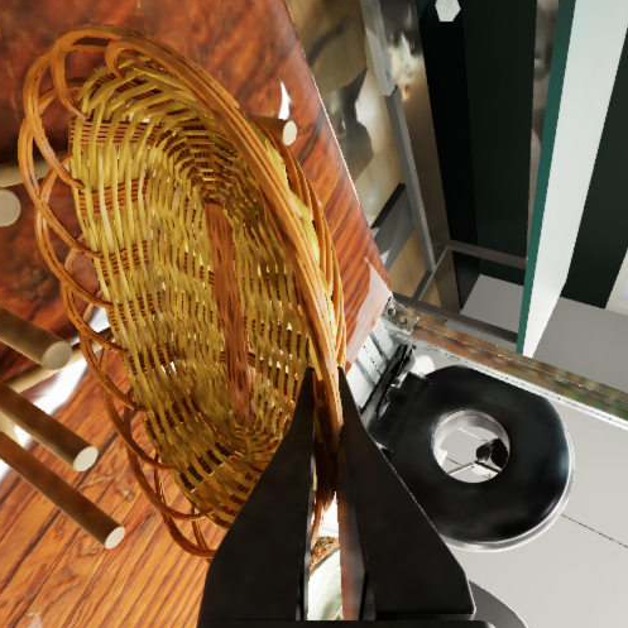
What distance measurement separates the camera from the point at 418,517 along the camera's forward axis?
11.4 cm

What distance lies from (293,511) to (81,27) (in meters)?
0.130

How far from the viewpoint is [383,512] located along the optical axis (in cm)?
11.5

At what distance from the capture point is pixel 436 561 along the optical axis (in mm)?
105

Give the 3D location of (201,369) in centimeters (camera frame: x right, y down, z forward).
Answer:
(-5.5, 2.7, 23.4)

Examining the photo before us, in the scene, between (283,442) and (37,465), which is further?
(37,465)

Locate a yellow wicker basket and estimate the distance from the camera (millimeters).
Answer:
(202, 181), 174 millimeters

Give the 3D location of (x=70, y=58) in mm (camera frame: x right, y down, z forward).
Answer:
(-110, -114, 217)

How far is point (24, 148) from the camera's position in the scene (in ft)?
0.554

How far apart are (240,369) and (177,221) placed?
6.8 cm

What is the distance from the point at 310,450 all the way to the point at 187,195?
111 mm

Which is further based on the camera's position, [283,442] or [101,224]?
[101,224]

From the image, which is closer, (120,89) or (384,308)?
(120,89)

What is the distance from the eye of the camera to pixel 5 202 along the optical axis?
11.6 centimetres

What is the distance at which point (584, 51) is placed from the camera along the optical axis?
1.045 m

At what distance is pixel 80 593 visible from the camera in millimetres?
328

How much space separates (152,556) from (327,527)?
42.0cm

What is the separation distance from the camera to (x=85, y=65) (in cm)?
22.3
